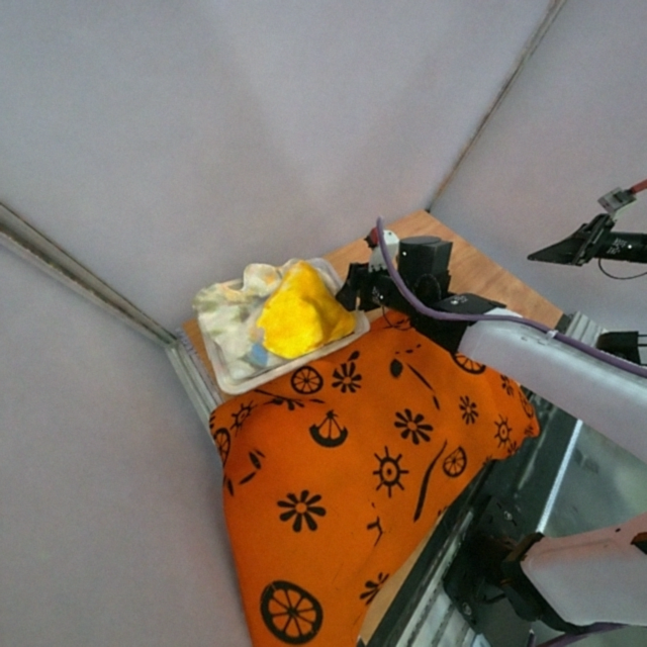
[request] How far back from the lens is the white container at (x=212, y=350)? Answer in mm. Number only.
[reply] 392
[request] What's the camera's distance to the white patterned cloth at (x=218, y=322)? Answer in mm. Number only.
[reply] 374
[request] Please compute the straight-line distance between the white patterned cloth at (x=218, y=322) and the white container at (x=212, y=350). Answer in mm. Number only.
[reply] 61
[request] how far apart the yellow cloth at (x=300, y=329) and the point at (x=526, y=483)
Answer in mm. Number only.
[reply] 628
